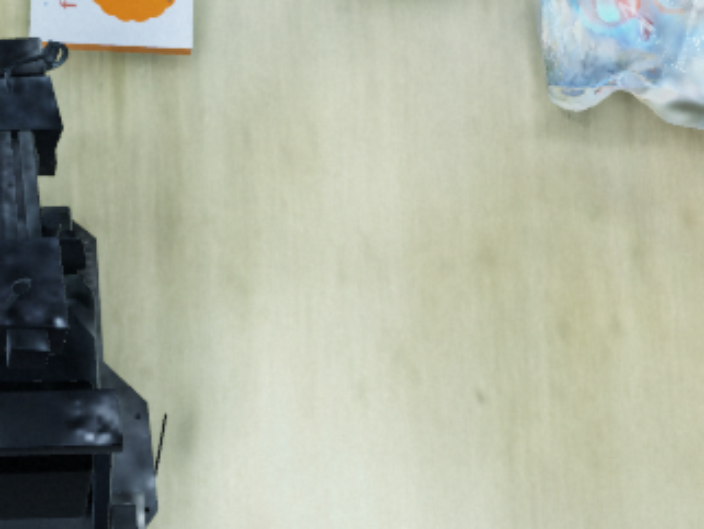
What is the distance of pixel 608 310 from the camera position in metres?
2.162

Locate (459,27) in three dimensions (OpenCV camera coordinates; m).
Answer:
(0.067, -0.147, 2.227)

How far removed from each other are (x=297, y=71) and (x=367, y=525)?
0.296 m

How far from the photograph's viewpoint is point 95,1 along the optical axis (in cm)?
218.5

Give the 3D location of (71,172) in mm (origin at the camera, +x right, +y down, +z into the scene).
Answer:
(-169, -55, 2157)

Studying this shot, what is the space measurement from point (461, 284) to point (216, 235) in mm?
150

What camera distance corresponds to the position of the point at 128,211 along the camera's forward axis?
7.058 ft

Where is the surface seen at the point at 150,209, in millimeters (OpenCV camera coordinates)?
(-121, -33, 2154)

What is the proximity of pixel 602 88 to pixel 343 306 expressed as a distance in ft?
0.669

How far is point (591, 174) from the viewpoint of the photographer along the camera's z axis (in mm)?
2197

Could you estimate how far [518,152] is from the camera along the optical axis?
2.197m

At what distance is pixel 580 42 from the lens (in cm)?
218.9

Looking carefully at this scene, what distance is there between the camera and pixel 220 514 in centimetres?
208.1

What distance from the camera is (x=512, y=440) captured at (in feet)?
6.958

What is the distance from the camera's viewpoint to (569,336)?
215.2cm
